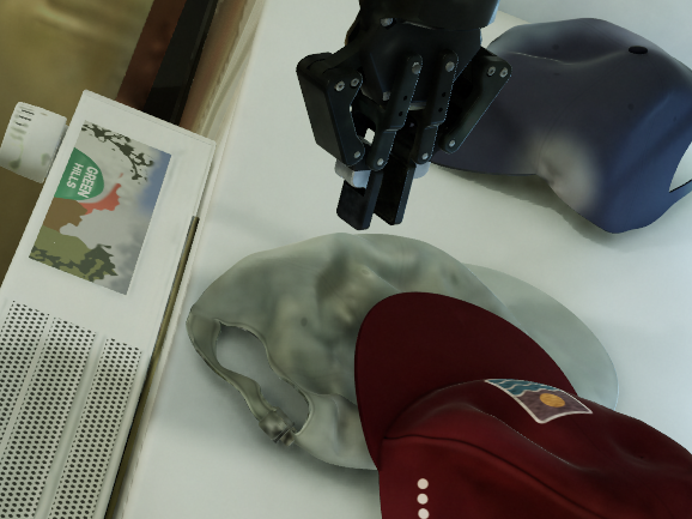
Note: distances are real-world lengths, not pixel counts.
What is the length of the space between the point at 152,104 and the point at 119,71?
31.82 inches

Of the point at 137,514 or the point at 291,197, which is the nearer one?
the point at 137,514

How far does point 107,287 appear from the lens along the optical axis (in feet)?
4.383

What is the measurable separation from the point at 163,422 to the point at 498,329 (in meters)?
0.237

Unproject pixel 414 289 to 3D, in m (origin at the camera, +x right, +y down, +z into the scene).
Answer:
(0.043, 0.019, 1.132)

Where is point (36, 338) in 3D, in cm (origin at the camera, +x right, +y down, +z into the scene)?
(-21.7, 5.5, 126.5)

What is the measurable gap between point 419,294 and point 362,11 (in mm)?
228

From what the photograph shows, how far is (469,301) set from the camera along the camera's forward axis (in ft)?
3.753

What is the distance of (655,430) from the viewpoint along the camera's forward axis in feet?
3.390

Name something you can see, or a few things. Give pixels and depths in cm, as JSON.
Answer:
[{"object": "red hat", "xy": [492, 493], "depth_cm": 96.2}, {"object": "picture card", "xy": [121, 191], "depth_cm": 143.3}]

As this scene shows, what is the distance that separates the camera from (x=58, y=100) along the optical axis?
75.64 inches

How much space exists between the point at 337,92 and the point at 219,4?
1.836 m

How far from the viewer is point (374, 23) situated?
92.1cm

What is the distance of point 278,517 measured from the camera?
0.972m

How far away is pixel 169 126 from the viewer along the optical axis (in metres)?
1.532

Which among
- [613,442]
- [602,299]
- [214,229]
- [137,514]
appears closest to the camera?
[137,514]

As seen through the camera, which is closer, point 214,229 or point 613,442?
point 613,442

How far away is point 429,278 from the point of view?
3.740 feet
